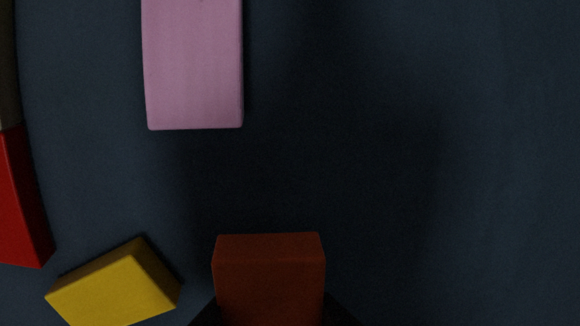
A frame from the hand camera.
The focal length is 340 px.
> aim check on the pink block @ <205, 85>, tolerance 3 cm
Return a boolean.
False
> How far ahead of your fingertips is the golden yellow block @ <142, 289>, counting only the way the gripper faces? [cm] Roughly is fine.
2 cm
> Lateral offset direction of the golden yellow block @ <142, 289> relative to the TCP: left or right?
Left
> Should the end effector go left or right so it's aligned with the red rectangular block @ <6, 169>?
Left
> Would the pink block @ <205, 85> remain out ahead of the end effector after it moves 3 cm forward? Return a boolean.
False
> In this picture, how far from the camera is the red rectangular block @ <6, 169>? [cm] Roughly is fine.
10 cm
